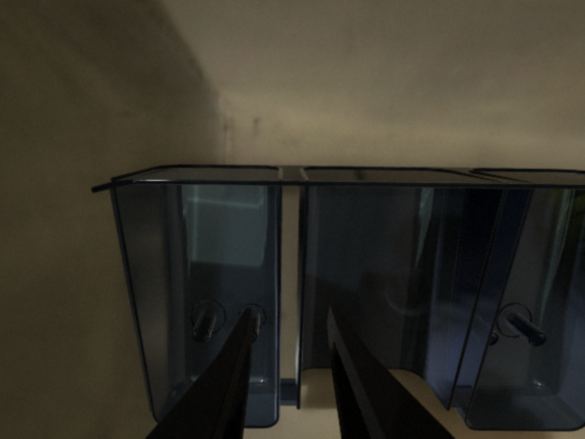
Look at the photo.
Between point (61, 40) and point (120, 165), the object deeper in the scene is point (120, 165).
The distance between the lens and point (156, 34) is 14.1 cm.
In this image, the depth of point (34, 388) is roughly 13.6 cm.
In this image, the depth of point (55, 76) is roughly 13.9 cm.
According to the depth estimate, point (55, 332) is 14.5 cm from the camera.
